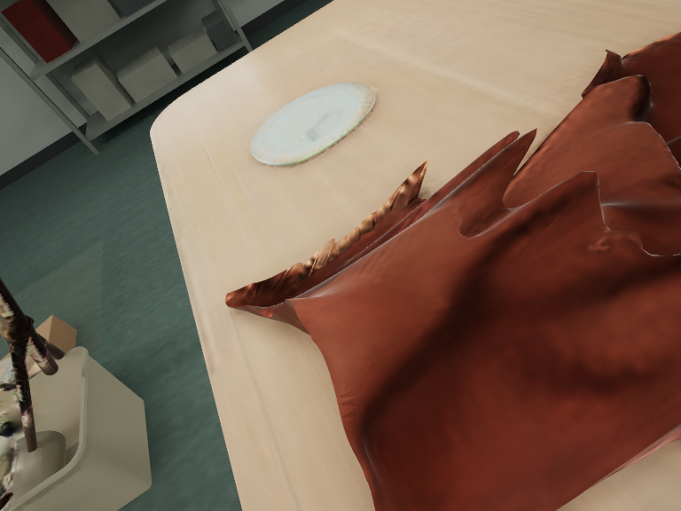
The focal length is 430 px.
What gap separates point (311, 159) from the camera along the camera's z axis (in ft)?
0.778

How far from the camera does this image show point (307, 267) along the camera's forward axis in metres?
0.174

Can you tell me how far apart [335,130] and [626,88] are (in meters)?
0.137

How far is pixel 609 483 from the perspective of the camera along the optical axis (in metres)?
0.097

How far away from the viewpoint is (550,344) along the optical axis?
8.8 cm

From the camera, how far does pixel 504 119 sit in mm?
195

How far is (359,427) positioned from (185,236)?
0.180m

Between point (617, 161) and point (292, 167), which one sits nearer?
point (617, 161)

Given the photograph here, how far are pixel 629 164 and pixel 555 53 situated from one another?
0.115 metres

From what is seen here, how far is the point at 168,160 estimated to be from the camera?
314 millimetres

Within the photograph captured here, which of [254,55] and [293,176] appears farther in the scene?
[254,55]

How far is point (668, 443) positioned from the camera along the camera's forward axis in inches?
3.75

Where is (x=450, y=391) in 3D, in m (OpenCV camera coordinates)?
(0.024, 0.029, 0.092)

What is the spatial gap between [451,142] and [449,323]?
127 mm

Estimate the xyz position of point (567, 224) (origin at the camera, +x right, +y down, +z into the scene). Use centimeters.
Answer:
(5.1, -0.7, 9.6)

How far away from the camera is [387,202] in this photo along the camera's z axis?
181 millimetres

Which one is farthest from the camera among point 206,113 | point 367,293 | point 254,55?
point 254,55
